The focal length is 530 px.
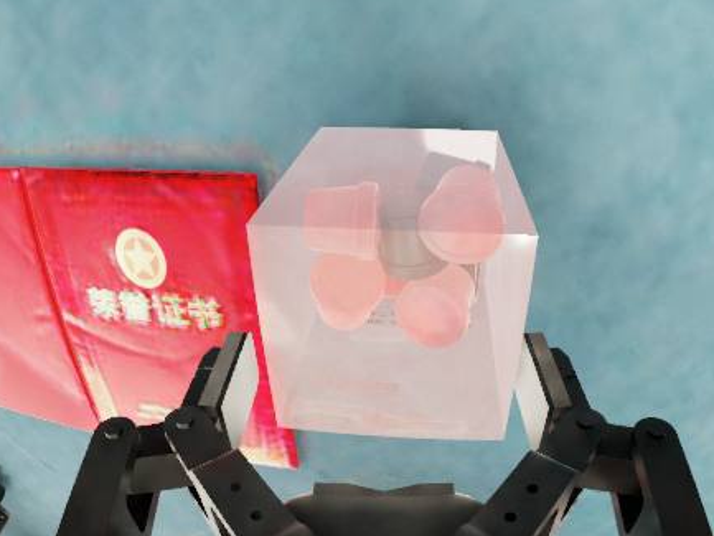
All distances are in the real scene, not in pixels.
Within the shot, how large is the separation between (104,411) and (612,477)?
0.358 metres

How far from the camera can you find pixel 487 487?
35.7cm

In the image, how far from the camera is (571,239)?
0.255 m

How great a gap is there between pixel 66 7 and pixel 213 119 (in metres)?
0.105

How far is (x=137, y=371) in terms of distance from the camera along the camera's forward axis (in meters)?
0.336

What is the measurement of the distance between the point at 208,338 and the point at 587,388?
231mm

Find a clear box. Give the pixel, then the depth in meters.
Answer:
(338, 256), 0.152 meters

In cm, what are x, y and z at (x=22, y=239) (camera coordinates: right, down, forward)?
(-21.5, -1.4, 29.8)

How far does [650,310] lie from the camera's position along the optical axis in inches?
10.59

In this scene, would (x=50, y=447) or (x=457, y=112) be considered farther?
(x=50, y=447)

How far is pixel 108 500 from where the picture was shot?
0.104m

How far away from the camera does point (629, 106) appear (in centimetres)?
21.7

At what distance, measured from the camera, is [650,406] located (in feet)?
0.997

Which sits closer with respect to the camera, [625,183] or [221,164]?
[625,183]

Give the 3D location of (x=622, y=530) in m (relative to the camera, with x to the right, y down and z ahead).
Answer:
(0.066, 0.068, 0.113)

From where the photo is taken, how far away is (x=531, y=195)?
246 millimetres

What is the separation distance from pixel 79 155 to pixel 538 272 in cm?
25.9

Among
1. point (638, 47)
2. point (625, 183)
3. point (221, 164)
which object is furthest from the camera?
point (221, 164)
